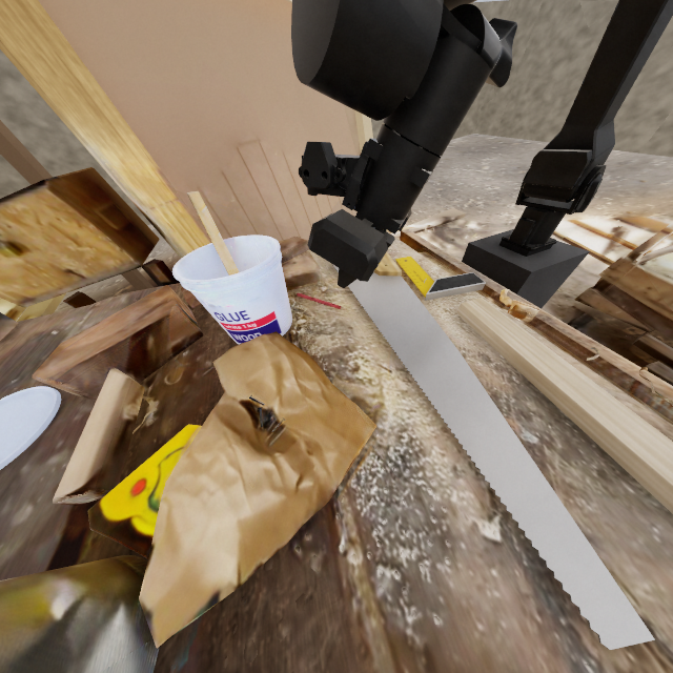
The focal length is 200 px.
1. So how far is point (414, 17) from the wooden offcut at pixel (92, 473)? Answer in millimeters. Format: JSON
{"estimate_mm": 359}
2. The brown paper bag at pixel (287, 452): less than 70 millimetres from camera? Format: JSON
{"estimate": false}
3. Please tell me the depth of the handsaw at pixel (572, 569) as seen from the camera. Answer in millimeters. Format: JSON
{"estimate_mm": 124}
4. Tell me if the light wooden strip at pixel (615, 440) is farther away than the light wooden stirring stick at pixel (203, 209). Format: JSON
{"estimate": false}
